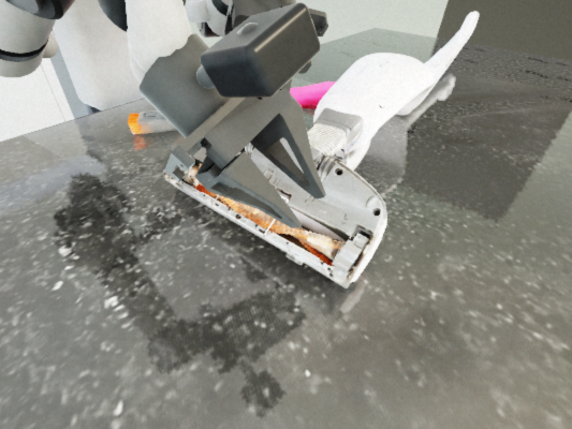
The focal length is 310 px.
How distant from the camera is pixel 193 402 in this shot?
0.713 feet

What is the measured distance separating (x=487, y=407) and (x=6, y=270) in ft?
1.388

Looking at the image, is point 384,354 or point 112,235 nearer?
point 384,354

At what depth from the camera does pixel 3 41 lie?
269mm

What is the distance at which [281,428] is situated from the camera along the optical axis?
20.7 cm

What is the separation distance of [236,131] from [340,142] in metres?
0.208

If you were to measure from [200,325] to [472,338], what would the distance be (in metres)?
0.233

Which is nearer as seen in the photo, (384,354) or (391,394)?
(391,394)

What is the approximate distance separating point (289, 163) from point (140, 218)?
0.203 metres

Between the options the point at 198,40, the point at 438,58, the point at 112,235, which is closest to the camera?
the point at 198,40

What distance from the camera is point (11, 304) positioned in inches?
10.68

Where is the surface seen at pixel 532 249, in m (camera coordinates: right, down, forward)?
(0.286, 0.040, 0.349)

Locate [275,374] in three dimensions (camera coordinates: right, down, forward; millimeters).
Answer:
(-8, 121, 233)

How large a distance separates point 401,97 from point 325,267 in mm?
303

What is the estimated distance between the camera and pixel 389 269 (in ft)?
1.040

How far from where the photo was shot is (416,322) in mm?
272

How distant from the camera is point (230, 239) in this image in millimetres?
341

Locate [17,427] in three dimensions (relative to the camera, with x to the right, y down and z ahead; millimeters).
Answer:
(-171, 136, 204)

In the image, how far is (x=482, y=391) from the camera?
0.750ft

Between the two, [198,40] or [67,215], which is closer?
[198,40]

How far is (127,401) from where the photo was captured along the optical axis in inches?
8.53

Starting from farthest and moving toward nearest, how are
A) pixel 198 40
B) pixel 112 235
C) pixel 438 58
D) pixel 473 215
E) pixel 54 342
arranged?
pixel 438 58, pixel 473 215, pixel 112 235, pixel 54 342, pixel 198 40

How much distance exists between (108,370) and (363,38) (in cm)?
141.0
